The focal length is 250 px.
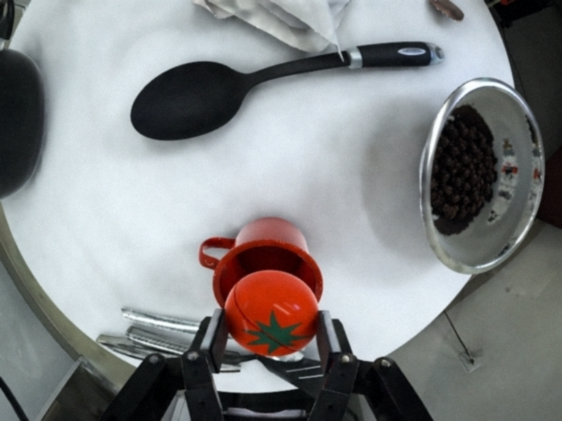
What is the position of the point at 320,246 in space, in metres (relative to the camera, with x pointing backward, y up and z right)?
(-0.271, -0.041, 0.045)

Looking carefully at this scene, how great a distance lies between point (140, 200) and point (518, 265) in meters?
1.74

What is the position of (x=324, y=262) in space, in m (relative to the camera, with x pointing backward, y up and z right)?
(-0.276, -0.060, 0.050)

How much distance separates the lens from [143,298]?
0.30m

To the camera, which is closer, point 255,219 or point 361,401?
point 255,219

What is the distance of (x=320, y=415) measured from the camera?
66 mm

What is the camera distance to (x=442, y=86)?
0.710ft

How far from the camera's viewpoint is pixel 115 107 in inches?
8.83

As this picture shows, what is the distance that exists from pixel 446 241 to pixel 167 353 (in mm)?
408

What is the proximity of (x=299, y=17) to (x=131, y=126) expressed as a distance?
20.9cm

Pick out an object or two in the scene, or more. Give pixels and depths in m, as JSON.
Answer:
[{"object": "red tomato", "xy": [290, 310], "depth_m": 0.126}, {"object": "silver bowl", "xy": [491, 233], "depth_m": 0.220}, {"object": "black serving spoon", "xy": [221, 96], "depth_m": 0.222}]

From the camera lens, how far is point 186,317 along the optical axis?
303 millimetres

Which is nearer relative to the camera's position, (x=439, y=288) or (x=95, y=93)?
(x=95, y=93)

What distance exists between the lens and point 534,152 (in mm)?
167

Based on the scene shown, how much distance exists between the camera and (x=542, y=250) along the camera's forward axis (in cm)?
85.7

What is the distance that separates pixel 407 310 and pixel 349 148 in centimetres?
24.4

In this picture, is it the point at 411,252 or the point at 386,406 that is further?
the point at 411,252

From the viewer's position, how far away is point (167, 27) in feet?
0.66
